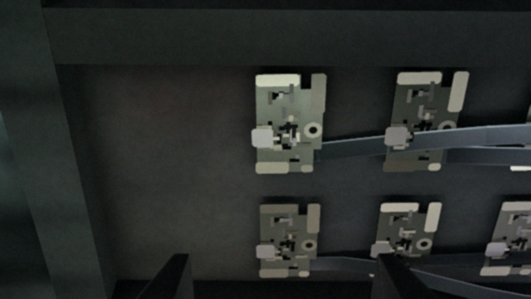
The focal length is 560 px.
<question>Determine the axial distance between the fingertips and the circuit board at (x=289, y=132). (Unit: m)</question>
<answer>Approx. 0.07 m.</answer>
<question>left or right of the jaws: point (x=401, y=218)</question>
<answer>Right for point (x=401, y=218).</answer>
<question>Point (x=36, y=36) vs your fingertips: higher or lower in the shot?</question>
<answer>In the shot, point (x=36, y=36) appears higher than the fingertips.</answer>
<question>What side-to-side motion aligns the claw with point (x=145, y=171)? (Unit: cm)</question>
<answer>4 cm to the left or so.</answer>
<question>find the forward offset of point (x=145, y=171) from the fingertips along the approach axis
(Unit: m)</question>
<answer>Roughly 0.08 m ahead of the tips.</answer>
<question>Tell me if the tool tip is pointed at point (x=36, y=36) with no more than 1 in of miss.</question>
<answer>no</answer>
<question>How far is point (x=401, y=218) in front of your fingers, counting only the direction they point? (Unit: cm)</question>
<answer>Point (x=401, y=218): 7 cm.</answer>
